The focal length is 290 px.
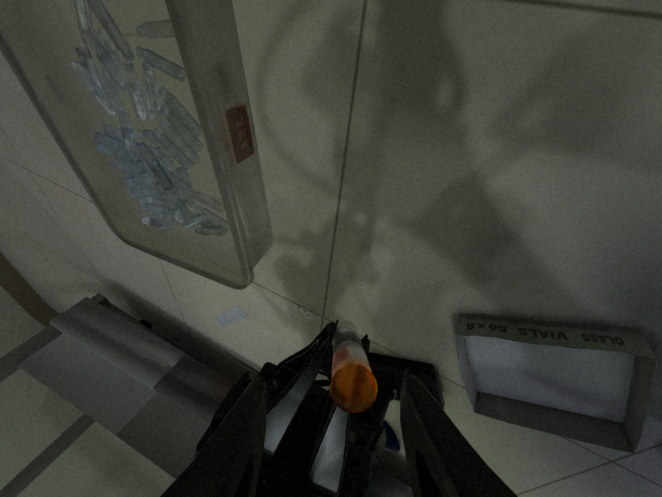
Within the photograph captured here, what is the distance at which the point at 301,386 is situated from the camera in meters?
0.152

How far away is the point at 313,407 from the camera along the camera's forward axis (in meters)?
0.195

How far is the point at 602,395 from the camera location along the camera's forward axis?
309mm

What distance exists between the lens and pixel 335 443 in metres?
0.150

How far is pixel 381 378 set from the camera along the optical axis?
42.8 cm

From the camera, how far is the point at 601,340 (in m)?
0.255

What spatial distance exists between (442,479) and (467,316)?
297 mm

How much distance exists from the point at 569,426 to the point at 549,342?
5.84 inches

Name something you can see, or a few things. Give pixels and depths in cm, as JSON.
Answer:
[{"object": "glass vial", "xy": [171, 204], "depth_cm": 41.5}, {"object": "shallow cardboard box", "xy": [535, 386], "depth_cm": 34.5}, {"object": "white slotted strip", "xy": [227, 316], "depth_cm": 64.7}, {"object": "orange-capped vial", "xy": [357, 380], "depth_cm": 9.7}]

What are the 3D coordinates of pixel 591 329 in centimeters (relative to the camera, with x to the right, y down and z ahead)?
(23.8, 7.4, 26.7)

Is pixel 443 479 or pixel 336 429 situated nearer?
pixel 443 479

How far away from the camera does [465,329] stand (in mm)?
315

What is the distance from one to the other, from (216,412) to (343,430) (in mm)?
80

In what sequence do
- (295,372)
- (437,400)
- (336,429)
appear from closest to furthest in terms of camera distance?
(336,429) < (295,372) < (437,400)

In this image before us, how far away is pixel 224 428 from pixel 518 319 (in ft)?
1.054

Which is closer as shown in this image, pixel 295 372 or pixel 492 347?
pixel 295 372

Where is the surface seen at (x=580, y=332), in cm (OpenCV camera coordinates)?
(22.9, 7.7, 26.8)

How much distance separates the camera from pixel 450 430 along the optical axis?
2.75 inches
